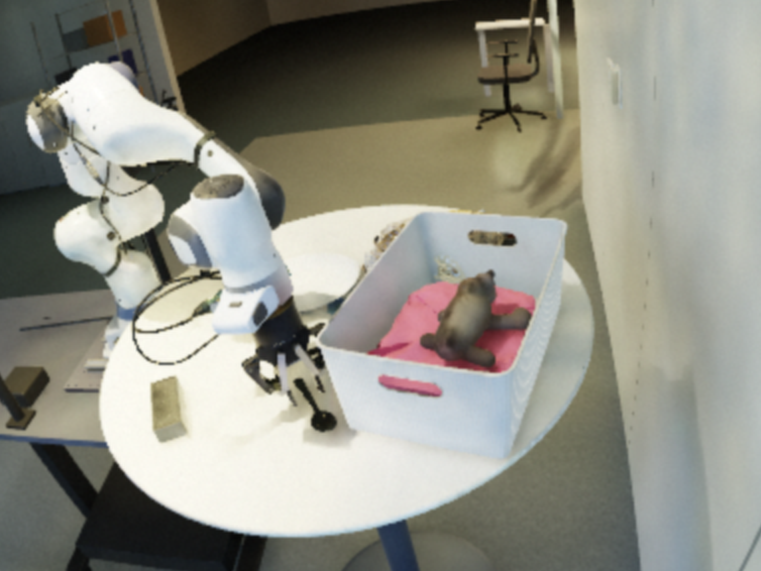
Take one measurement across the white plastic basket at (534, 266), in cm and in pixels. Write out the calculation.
Actual span ≈ 29.6 cm
Opposite edges: (343, 302), (546, 343)
Apparent span = sqrt((546 - 343)^2 + (343 - 302)^2) = 207 px
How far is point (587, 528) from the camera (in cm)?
179.9
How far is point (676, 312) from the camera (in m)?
1.278
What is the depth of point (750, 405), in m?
0.788
